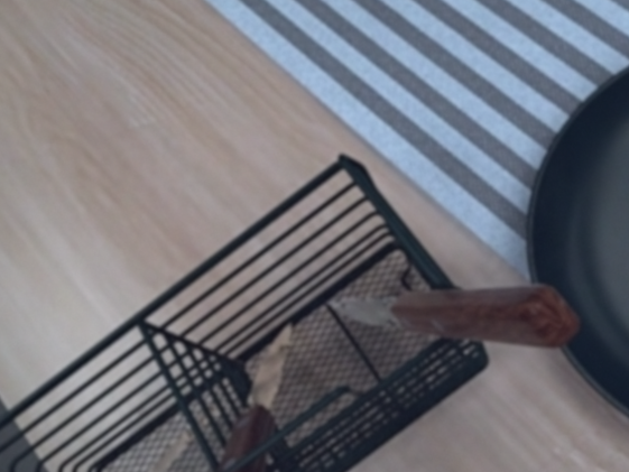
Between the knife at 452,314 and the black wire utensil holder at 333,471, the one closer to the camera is the knife.
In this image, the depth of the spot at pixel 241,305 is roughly 16.0 inches.
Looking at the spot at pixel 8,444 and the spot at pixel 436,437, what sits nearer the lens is the spot at pixel 8,444.
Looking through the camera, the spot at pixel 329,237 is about 15.9 inches away.
